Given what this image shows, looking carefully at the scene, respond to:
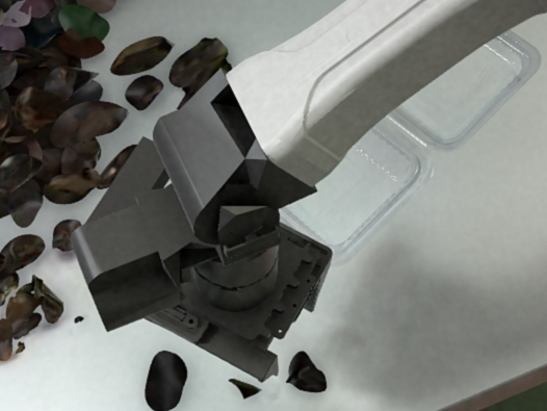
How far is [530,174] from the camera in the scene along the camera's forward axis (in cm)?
94.4

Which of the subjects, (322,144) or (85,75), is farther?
(85,75)

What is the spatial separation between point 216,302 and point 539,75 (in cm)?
40.9

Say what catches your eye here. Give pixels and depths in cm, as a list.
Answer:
- loose mushroom [306, 380]: 89.8 cm

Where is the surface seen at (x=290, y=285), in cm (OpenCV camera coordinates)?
(1.2, 5.5, 76.2)

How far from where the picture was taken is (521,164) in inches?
37.39

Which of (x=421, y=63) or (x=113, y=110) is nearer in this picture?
(x=421, y=63)

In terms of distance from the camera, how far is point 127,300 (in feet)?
2.14

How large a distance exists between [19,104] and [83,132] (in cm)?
6.9

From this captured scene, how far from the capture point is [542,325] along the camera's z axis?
88.4 cm

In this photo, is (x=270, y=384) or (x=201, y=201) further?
(x=270, y=384)

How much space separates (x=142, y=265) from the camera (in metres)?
0.64

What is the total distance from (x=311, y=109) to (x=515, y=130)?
0.44 m

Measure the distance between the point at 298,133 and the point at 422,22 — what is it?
85mm

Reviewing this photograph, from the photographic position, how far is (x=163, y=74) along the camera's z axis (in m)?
1.08

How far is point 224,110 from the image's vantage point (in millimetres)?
611

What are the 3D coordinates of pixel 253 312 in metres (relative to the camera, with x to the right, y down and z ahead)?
(-0.014, 0.072, 0.753)

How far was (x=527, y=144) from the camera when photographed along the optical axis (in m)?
0.96
